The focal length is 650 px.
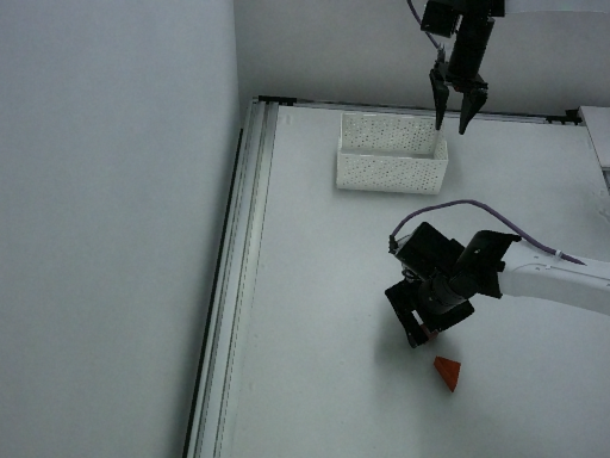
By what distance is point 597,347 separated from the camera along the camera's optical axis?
1.11 metres

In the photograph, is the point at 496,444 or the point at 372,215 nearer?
the point at 496,444

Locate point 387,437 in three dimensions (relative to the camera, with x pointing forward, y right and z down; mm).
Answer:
(999, 127, 319)

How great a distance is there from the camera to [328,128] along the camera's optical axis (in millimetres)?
1429

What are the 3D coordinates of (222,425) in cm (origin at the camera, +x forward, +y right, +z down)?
(103.6, -13.2, 31.2)

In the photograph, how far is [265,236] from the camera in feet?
4.05

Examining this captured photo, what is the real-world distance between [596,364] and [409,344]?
0.31 m

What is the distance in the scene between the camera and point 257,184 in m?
1.35

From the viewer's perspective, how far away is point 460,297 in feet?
3.02

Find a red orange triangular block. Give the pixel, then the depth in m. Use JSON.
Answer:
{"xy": [448, 369], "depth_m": 1.042}

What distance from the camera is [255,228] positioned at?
1277 millimetres

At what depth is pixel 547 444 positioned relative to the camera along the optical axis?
1.00 metres

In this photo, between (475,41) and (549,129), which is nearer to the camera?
(475,41)

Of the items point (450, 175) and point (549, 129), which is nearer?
point (450, 175)

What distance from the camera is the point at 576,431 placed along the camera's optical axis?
1015 millimetres

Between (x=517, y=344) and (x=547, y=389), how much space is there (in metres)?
0.09

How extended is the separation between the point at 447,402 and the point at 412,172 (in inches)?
17.70

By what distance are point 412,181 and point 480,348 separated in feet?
1.19
